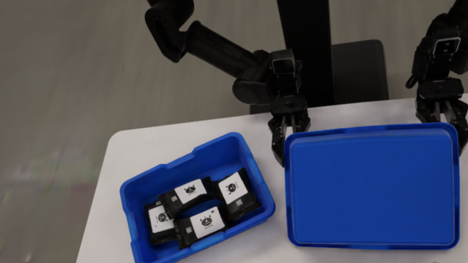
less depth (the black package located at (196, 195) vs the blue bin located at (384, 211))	the blue bin
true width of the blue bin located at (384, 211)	12.6 inches
